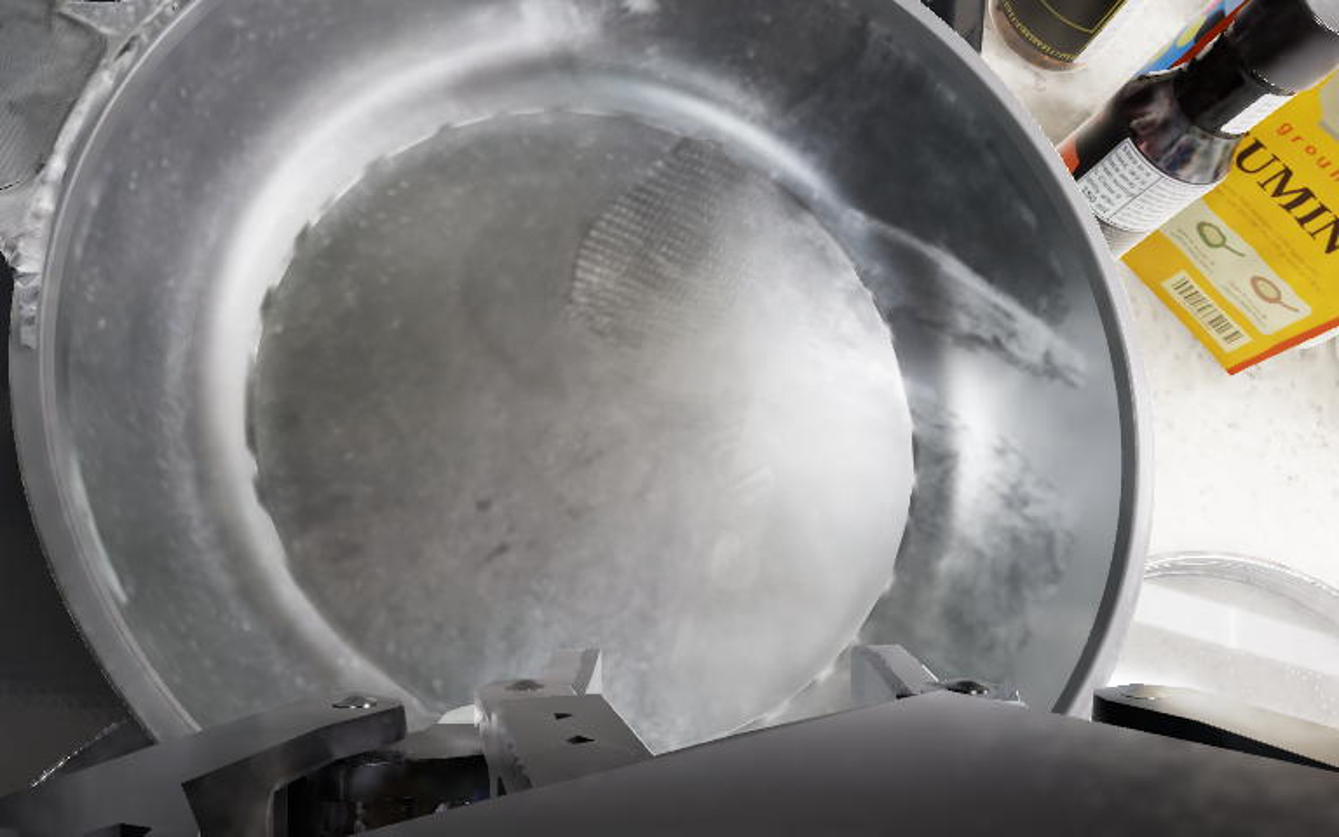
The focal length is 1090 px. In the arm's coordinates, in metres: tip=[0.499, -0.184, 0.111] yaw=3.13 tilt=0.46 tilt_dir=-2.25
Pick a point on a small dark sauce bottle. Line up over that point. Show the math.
Small dark sauce bottle: pixel (1203, 100)
Where the gripper would land: (578, 749)
Offset right in the image ≈ 0.193 m
Offset up in the image ≈ 0.207 m
Image right, in the arm's axes = (cos(yaw), sin(yaw)) = (cos(3.13), sin(3.13)) = (-1.000, 0.012)
Image up, in the arm's axes = (-sin(yaw), cos(yaw)) = (-0.012, -1.000)
Move = offset right × image right + offset up × image up = 0.193 × (-1.000, 0.012) + 0.207 × (-0.012, -1.000) = (-0.195, -0.205) m
New position = tip + move = (0.499, -0.184) + (-0.195, -0.205) = (0.304, -0.389) m
Length of the move = √((-0.195)² + (-0.205)²) = 0.283 m
Lined up to begin with (within 0.02 m)? 0.283 ≥ 0.02, so no
